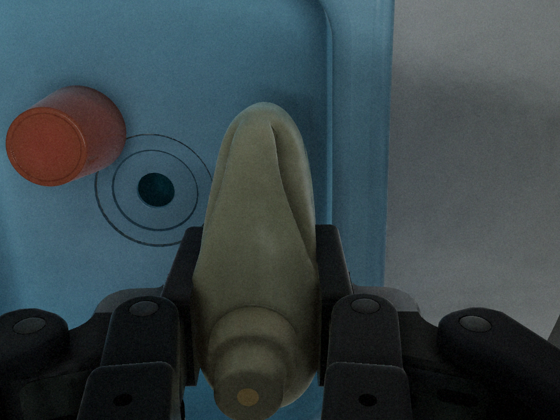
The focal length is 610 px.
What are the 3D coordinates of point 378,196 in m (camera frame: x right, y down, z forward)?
(0.038, -0.005, 0.233)

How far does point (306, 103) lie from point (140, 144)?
0.081 m

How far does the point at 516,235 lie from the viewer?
0.346 metres

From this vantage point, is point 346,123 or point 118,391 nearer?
point 118,391

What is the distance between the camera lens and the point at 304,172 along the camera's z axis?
0.479 feet

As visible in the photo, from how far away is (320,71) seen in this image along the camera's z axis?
0.267m

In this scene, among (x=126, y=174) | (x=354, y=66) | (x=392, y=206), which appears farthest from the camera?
(x=392, y=206)

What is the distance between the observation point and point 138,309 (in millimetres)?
108

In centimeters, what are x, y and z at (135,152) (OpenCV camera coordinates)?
(-6.9, -2.7, 29.0)

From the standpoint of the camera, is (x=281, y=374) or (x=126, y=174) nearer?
(x=281, y=374)

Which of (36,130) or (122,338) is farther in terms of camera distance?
(36,130)

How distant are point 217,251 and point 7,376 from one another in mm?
42

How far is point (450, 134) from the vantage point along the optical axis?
32.3cm

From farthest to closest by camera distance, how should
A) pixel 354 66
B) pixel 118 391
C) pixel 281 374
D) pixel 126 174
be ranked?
pixel 126 174 → pixel 354 66 → pixel 281 374 → pixel 118 391

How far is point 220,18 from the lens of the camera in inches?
10.33

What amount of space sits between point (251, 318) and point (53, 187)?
215 mm

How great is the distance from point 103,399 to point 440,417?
0.189 feet

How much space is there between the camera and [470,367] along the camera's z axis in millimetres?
98

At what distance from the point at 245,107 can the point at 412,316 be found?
7.10 inches

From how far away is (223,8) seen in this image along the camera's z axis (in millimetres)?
261

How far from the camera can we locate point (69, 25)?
0.265 meters

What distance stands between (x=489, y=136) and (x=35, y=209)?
9.27 inches

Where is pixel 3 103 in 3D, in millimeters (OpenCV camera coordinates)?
(-126, -49, 280)
